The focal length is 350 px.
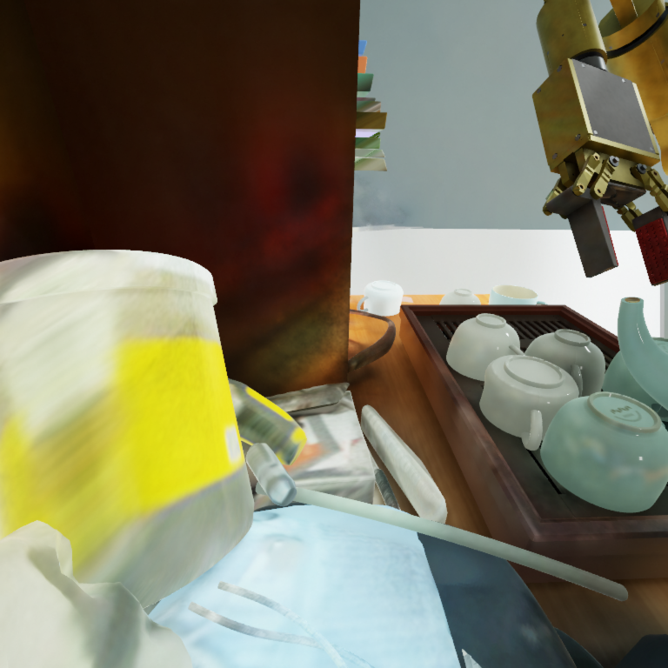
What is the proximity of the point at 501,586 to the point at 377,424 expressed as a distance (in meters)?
0.14

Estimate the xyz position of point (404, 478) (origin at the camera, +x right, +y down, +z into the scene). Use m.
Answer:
(0.051, 0.103, 0.251)

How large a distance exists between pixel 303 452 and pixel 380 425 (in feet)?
0.25

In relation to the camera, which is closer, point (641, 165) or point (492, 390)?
point (492, 390)

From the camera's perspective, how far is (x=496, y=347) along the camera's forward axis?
0.31 metres

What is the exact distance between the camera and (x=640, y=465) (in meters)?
0.19

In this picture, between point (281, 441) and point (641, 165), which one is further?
point (641, 165)

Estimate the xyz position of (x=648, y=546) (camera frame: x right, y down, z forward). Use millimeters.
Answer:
(164, 111, 184)

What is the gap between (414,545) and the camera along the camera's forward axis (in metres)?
0.17

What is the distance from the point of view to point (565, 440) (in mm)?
212

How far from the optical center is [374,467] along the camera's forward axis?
10.75 inches

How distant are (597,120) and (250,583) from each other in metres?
0.43

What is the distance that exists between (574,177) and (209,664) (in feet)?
1.36

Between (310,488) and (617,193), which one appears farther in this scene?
(617,193)

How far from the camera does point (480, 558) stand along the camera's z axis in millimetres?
173

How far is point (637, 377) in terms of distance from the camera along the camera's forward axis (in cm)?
24.2

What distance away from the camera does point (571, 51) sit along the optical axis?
1.135ft
